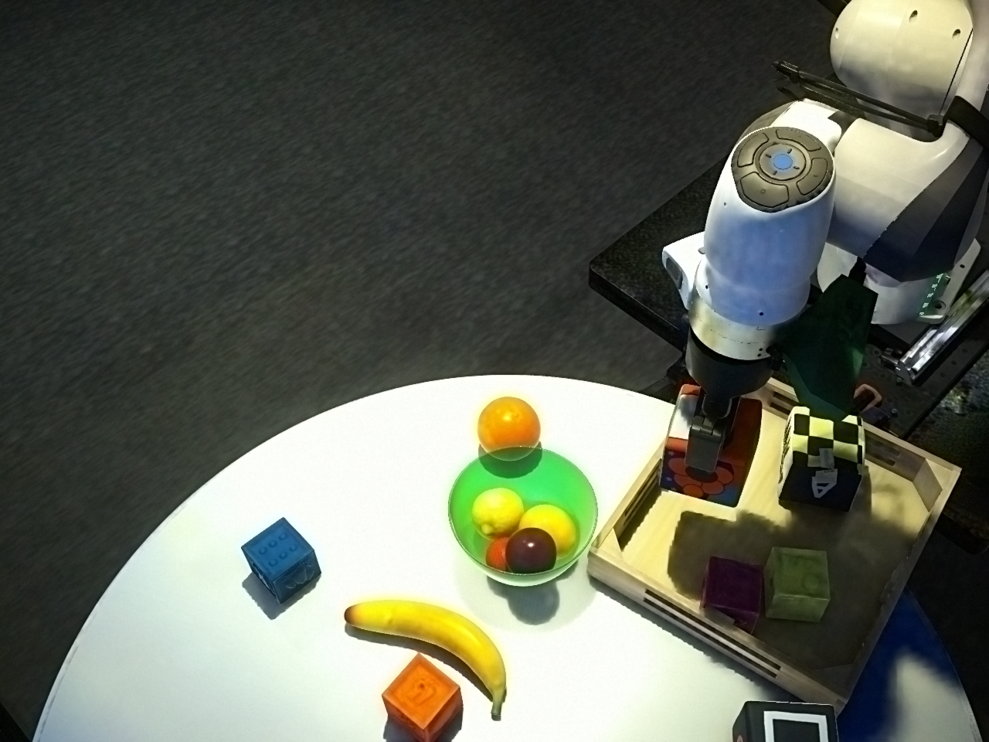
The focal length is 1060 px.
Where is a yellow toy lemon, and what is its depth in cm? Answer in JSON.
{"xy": [495, 512], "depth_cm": 109.8}
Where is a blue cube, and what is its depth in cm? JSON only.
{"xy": [271, 565], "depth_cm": 108.0}
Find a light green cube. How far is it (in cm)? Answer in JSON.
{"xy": [796, 593], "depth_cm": 104.1}
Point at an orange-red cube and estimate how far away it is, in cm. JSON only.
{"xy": [425, 705], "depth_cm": 99.0}
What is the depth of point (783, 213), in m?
0.722
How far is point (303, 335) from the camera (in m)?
2.698
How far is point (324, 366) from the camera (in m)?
2.636
